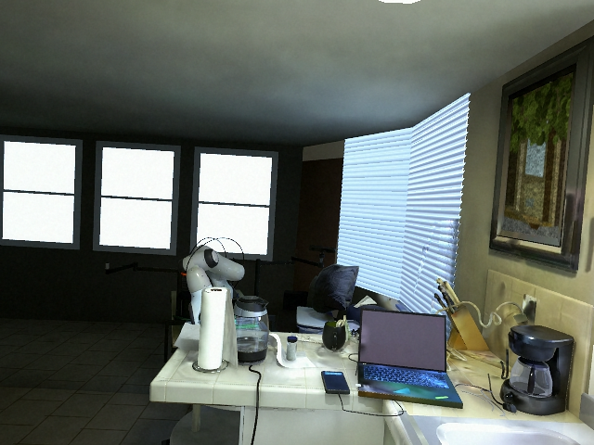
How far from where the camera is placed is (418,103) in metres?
2.389

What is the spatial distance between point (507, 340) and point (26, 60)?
2694 mm

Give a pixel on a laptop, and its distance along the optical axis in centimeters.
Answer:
(393, 368), 145.3 centimeters

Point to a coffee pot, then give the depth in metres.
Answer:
[527,382], 1.232 metres

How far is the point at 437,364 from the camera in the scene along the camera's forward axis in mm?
1452

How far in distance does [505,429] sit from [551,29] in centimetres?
132.3

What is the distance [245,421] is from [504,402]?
0.861m

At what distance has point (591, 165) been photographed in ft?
4.041

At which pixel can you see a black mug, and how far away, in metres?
(337, 338), 1.623 metres

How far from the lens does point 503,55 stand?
158.6cm

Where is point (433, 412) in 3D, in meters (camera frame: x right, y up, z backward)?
(0.424, -0.588, -1.199)

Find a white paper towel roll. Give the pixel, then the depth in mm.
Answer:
[218,334], 1383 mm

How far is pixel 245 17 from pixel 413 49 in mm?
691

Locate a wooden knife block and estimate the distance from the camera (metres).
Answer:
(463, 335), 1.744 metres

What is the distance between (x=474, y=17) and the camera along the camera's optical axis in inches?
50.84

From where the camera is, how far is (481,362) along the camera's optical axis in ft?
5.327

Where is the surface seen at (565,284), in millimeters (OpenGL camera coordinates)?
(913, -210, -1316)

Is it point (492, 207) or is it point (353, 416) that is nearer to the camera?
point (353, 416)

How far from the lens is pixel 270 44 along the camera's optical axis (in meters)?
1.616

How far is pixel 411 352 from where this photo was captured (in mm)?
1475

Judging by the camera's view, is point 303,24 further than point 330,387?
Yes

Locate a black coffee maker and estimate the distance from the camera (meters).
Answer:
[561,348], 1.221 meters

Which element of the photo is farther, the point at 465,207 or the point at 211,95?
the point at 211,95
